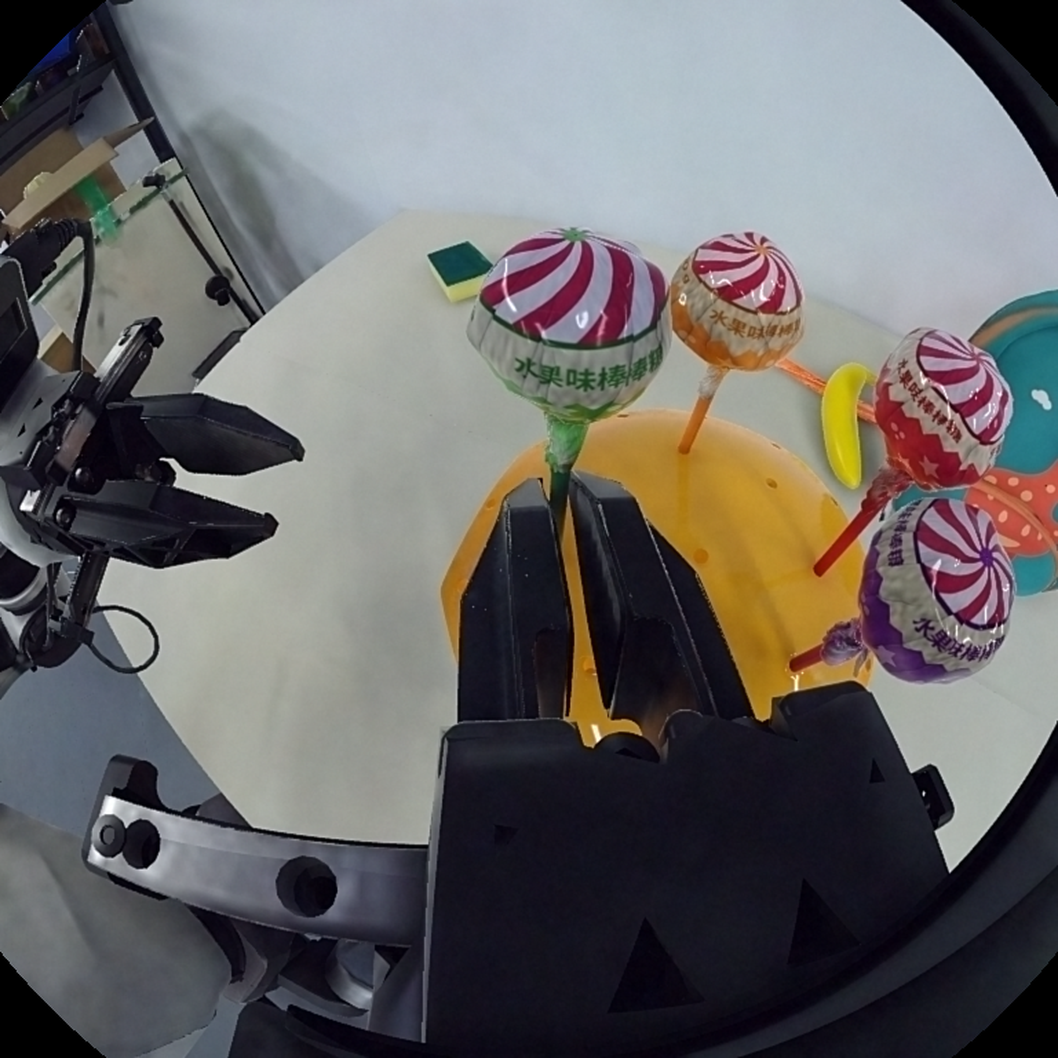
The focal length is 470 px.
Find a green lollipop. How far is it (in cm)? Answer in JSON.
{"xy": [557, 336], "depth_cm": 4.9}
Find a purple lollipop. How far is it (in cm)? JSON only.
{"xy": [929, 555], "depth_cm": 4.4}
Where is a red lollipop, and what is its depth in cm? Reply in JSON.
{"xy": [949, 411], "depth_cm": 4.9}
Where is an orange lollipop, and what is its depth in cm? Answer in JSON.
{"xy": [751, 287], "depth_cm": 6.3}
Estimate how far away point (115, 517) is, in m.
0.09
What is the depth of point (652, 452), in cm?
13.8
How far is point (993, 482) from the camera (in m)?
0.24
